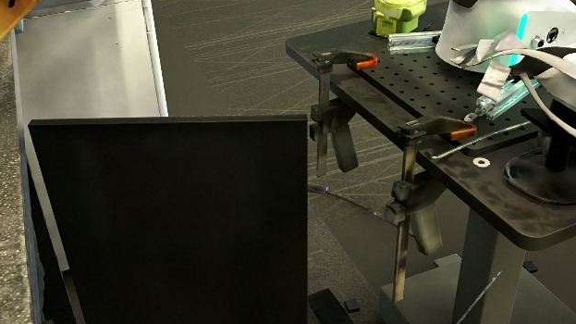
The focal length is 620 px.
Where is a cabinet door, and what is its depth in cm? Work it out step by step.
Pixel: (202, 290)
Opposite edges: (61, 240), (307, 240)
Size in the image = 307 - 61 = 246 px
True size ≈ 45.5 cm
Depth = focal length * true size / size in the image = 620 * 45.5 / 246 = 114.7 cm
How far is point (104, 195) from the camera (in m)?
1.08
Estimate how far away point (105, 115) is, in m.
1.44
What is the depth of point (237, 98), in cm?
246.2
